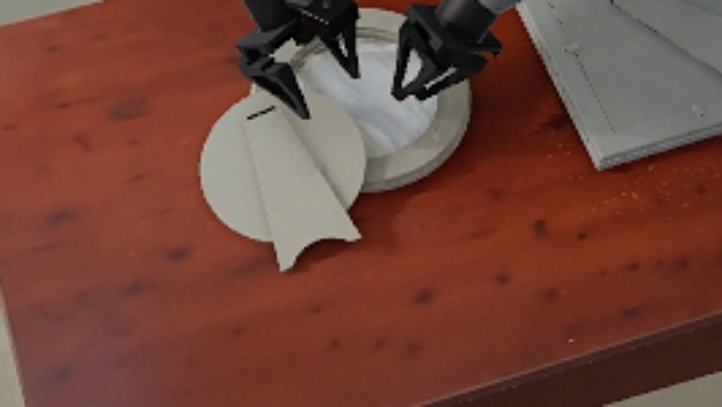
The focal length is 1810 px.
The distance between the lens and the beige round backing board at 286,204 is 6 ft.
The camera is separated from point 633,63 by 7 ft.
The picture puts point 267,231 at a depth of 6 ft.
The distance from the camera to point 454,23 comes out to 6 ft.
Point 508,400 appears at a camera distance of 7 ft.
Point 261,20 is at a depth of 6 ft.
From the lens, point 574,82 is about 6 ft away.
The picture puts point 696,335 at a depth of 7 ft.
